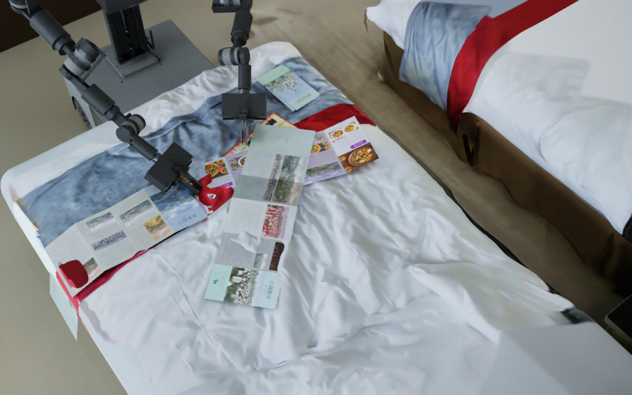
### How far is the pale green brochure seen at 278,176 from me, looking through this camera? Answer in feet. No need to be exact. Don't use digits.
Eight feet.

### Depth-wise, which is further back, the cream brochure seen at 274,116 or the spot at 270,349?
The cream brochure seen at 274,116.

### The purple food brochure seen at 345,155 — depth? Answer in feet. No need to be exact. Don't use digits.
Eight feet.

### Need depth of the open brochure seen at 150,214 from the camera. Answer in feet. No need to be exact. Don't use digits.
Eight feet.

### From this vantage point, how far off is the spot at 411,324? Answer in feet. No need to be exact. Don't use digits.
Seven feet.

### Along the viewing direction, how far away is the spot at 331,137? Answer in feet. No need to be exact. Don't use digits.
Nine feet.

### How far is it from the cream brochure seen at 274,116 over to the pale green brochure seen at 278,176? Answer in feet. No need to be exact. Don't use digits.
One foot.

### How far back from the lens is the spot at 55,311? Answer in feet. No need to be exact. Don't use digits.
Nine feet.

